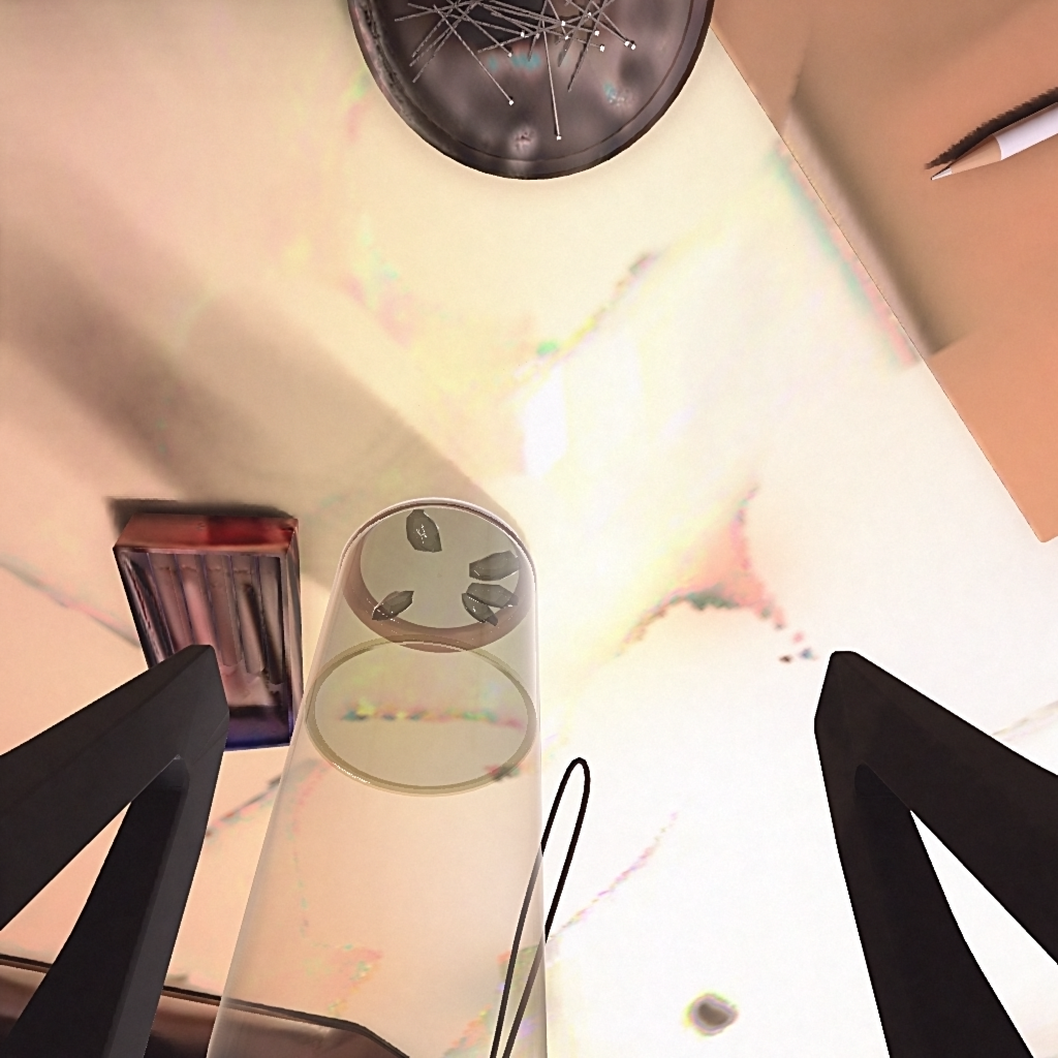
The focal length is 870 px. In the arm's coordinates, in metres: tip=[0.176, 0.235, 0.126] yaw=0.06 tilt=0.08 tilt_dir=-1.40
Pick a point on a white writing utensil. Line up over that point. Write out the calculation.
White writing utensil: pixel (1046, 126)
Spot straight below the gripper: (523, 246)
Gap right in the picture ≈ 0.136 m
Gap up in the picture ≈ 0.036 m
Picture right, in the arm's axes = (cos(yaw), sin(yaw)) = (cos(0.06), sin(0.06)) = (0.998, 0.060)
Picture up, in the arm's axes = (-sin(yaw), cos(yaw)) = (-0.060, 0.998)
Move = gap right × picture right + gap up × picture up = 0.136 × (0.998, 0.060) + 0.036 × (-0.060, 0.998) = (0.134, 0.044) m
Target = tip + move = (0.176, 0.235) + (0.134, 0.044) = (0.310, 0.279) m
Distance to move = √(0.134² + 0.044²) = 0.141 m
Lined up before the move (within 0.02 m)? 0.141 ≥ 0.02, so no
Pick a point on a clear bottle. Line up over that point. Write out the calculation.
Clear bottle: pixel (351, 848)
Spot straight below the gripper: (523, 246)
Gap right in the picture ≈ -0.038 m
Gap up in the picture ≈ -0.087 m
Picture right, in the arm's axes = (cos(yaw), sin(yaw)) = (cos(0.06), sin(0.06)) = (0.998, 0.060)
Picture up, in the arm's axes = (-sin(yaw), cos(yaw)) = (-0.060, 0.998)
Move = gap right × picture right + gap up × picture up = -0.038 × (0.998, 0.060) + (-0.087) × (-0.060, 0.998) = (-0.033, -0.089) m
Target = tip + move = (0.176, 0.235) + (-0.033, -0.089) = (0.143, 0.146) m
Distance to move = √((-0.033)² + (-0.089)²) = 0.095 m
Lined up before the move (within 0.02 m)? 0.095 ≥ 0.02, so no
